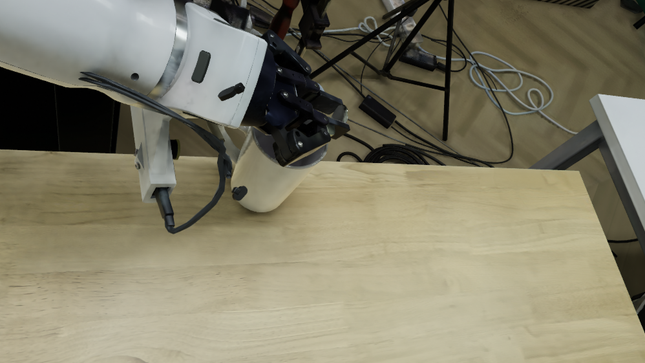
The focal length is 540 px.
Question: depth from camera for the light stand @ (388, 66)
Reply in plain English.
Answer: The depth is 1746mm.

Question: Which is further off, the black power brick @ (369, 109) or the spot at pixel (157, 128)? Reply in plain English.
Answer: The black power brick @ (369, 109), by depth.

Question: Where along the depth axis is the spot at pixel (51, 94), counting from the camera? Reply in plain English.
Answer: 978mm from the camera.

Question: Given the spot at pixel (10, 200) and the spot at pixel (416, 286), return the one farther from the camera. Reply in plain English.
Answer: That's the spot at pixel (416, 286).

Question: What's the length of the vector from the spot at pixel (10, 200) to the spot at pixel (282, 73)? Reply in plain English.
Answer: Just about 313mm.

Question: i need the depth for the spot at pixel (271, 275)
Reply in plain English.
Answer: Its depth is about 620mm.

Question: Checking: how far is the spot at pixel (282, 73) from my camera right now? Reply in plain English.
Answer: 484mm, roughly.

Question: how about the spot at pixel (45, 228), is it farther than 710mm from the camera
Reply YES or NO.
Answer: NO

